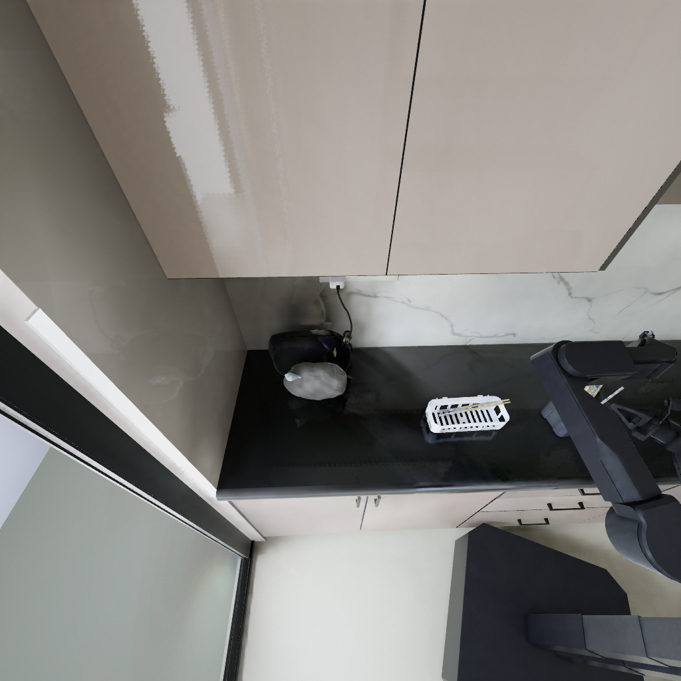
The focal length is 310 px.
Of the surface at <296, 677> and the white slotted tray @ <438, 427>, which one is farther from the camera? The surface at <296, 677>.
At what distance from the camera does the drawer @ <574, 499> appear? 46.0 inches.
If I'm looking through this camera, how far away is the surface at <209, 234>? 23.0 inches.
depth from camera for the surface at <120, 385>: 19.9 inches.
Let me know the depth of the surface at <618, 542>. 24.4 inches.
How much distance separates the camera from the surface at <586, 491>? 42.6 inches.
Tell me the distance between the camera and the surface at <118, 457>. 23.3 inches.
